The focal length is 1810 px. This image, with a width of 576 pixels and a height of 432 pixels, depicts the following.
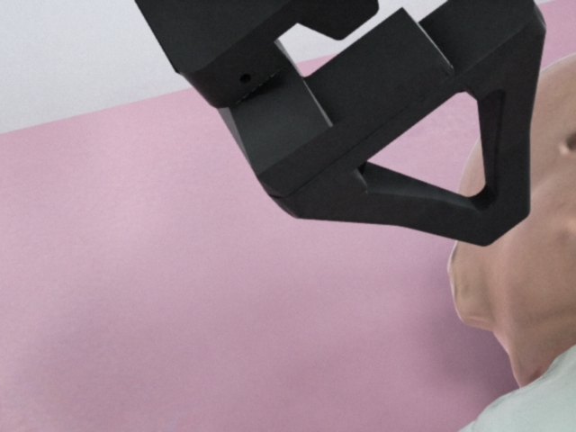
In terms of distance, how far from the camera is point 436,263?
2.458 feet

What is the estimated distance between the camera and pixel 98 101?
941mm

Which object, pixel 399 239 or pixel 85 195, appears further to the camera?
pixel 85 195

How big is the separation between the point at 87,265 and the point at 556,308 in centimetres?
28.1

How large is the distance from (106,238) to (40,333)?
7.2 cm

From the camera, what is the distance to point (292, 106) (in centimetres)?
37.3

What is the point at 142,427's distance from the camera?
689mm

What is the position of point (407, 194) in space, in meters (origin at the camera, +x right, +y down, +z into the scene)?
(0.027, -0.005, 0.403)

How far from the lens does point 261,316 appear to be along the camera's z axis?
29.09 inches

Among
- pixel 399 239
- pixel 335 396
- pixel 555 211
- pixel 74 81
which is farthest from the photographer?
pixel 74 81

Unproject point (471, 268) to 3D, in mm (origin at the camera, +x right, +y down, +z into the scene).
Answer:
(62, 18, 618)

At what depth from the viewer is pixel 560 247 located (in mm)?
570

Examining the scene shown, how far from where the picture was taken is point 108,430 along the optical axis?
27.22 inches

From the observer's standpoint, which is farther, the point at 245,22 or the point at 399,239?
the point at 399,239

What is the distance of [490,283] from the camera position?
60.9cm

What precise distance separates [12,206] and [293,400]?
0.226 meters

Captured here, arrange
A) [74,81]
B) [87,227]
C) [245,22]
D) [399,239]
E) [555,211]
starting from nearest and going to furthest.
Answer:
[245,22] → [555,211] → [399,239] → [87,227] → [74,81]

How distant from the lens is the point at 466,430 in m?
0.569

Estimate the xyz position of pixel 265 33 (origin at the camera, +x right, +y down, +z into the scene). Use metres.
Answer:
(-0.004, -0.037, 0.366)

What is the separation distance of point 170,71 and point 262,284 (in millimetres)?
214

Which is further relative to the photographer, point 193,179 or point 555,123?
point 193,179

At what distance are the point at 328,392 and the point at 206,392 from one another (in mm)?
48

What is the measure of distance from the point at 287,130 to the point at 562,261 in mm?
220
